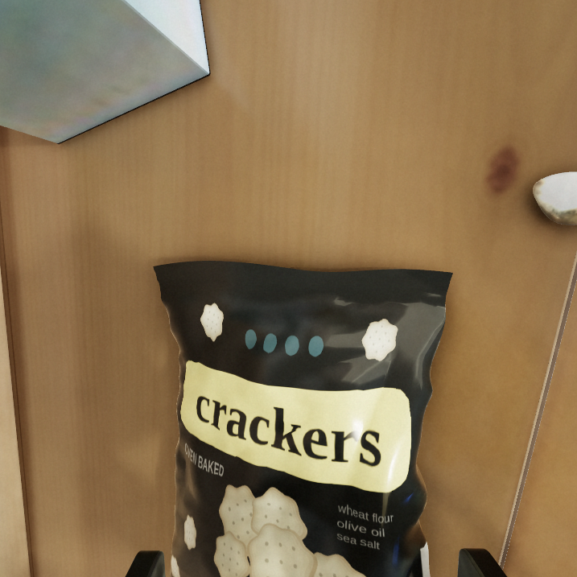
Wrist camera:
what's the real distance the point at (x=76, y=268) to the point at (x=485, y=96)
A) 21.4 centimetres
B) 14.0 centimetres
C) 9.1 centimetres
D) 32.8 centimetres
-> A
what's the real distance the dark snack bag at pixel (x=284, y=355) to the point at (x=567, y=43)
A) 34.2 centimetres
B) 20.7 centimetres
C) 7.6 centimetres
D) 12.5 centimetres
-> D
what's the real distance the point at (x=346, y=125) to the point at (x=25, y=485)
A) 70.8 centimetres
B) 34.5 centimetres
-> B
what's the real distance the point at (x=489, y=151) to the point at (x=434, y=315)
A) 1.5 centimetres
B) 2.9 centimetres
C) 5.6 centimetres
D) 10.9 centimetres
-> C
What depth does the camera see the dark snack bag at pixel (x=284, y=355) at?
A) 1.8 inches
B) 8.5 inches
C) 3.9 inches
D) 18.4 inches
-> C
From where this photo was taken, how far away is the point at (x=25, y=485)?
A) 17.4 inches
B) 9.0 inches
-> B
